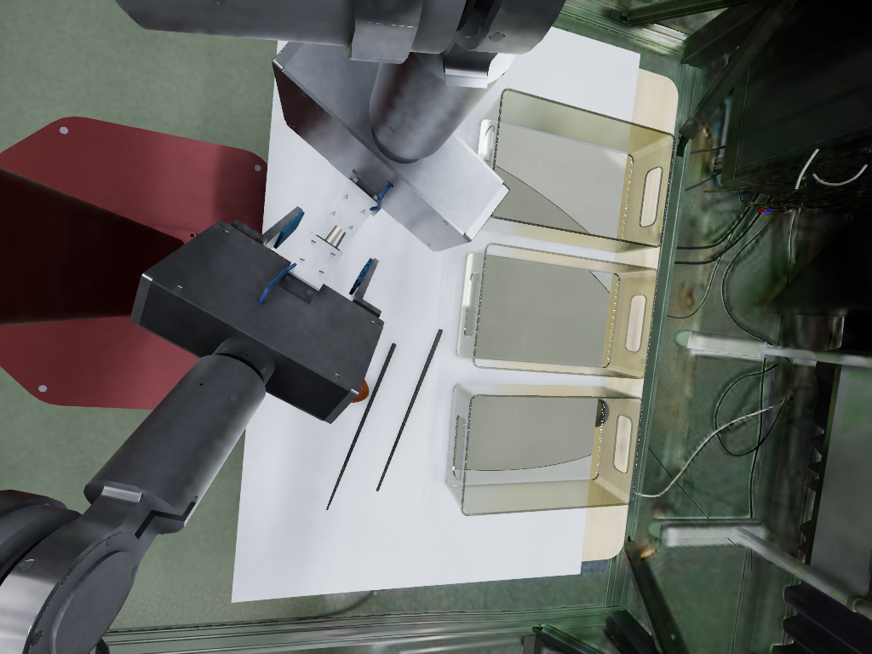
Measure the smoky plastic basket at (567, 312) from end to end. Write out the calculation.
Real size ≈ 27.4 cm
Endpoints: (459, 302), (652, 324)
Size in the image = √((652 − 459)² + (324 − 302)²) = 194 px
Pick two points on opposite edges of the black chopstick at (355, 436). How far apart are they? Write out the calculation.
Real size ≈ 23.7 cm
Endpoints: (326, 509), (394, 343)
Size in the image = √((394 − 326)² + (509 − 343)²) = 179 px
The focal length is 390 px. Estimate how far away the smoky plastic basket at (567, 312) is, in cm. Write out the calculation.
Distance from the camera = focal length × real size / size in the image = 390 × 27.4 / 194 = 55.1 cm
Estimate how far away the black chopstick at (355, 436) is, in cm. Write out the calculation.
Distance from the camera = focal length × real size / size in the image = 390 × 23.7 / 179 = 51.6 cm
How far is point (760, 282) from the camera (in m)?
1.505
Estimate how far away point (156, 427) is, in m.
0.184
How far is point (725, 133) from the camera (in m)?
1.432
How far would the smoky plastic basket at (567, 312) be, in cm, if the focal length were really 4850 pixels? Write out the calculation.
Distance from the camera = focal length × real size / size in the image = 4850 × 27.4 / 194 = 685.0 cm
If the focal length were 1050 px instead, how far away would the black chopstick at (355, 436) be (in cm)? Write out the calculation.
Distance from the camera = focal length × real size / size in the image = 1050 × 23.7 / 179 = 139.0 cm
